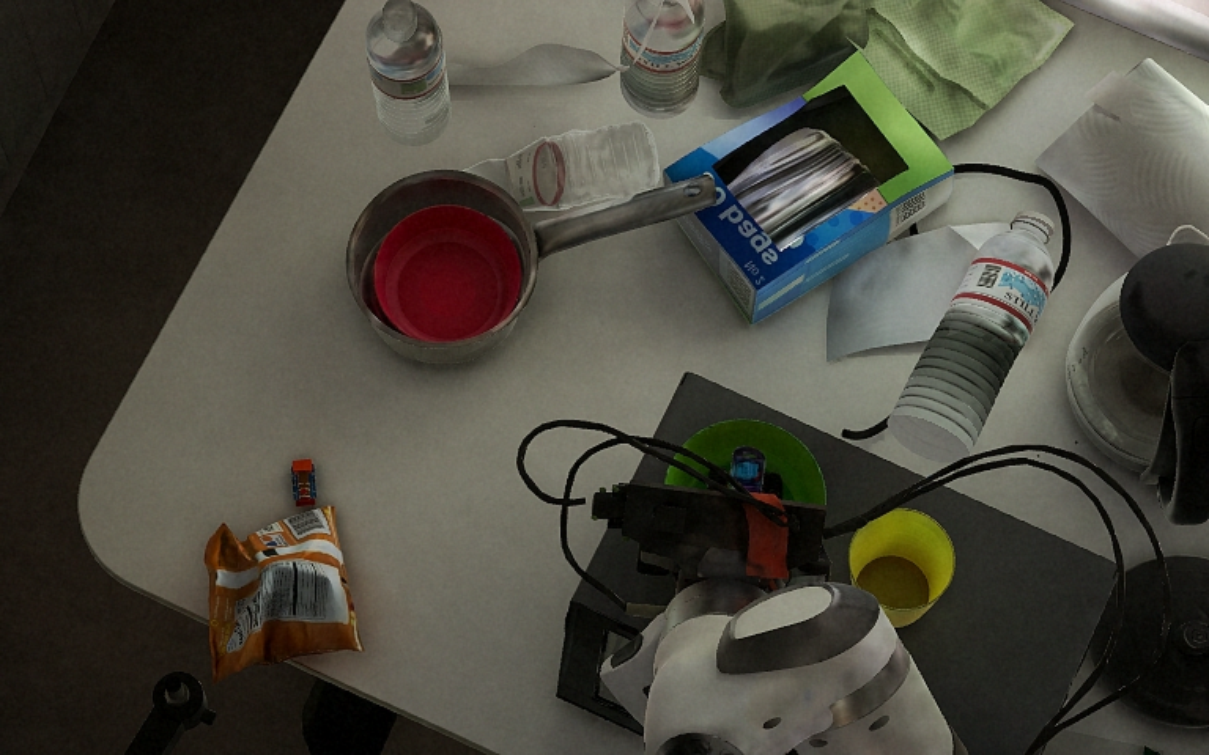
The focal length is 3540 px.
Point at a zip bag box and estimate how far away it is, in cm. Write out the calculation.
Pixel: (822, 175)
Edges: (699, 253), (914, 120)
Apparent size = √((914 − 699)² + (253 − 120)²) = 253 px
True size ≈ 20.5 cm
Depth = focal length × true size / apparent size = 3540 × 20.5 / 253 = 286.8 cm
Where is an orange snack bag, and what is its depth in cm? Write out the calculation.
Pixel: (303, 585)
Edges: (209, 605), (347, 576)
Apparent size = √((347 − 209)² + (605 − 576)²) = 141 px
True size ≈ 11.2 cm
Depth = focal length × true size / apparent size = 3540 × 11.2 / 141 = 281.2 cm
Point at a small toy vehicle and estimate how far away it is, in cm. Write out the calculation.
Pixel: (306, 466)
Edges: (303, 459), (303, 506)
Apparent size = 506 − 459 = 47 px
True size ≈ 3.8 cm
Depth = focal length × true size / apparent size = 3540 × 3.8 / 47 = 286.2 cm
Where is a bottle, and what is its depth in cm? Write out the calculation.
Pixel: (950, 395)
Edges: (919, 455), (1042, 214)
Apparent size = √((1042 − 919)² + (455 − 214)²) = 271 px
True size ≈ 22.7 cm
Depth = focal length × true size / apparent size = 3540 × 22.7 / 271 = 296.5 cm
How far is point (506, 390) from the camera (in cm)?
287.4
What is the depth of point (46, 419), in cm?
365.2
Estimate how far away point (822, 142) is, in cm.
289.2
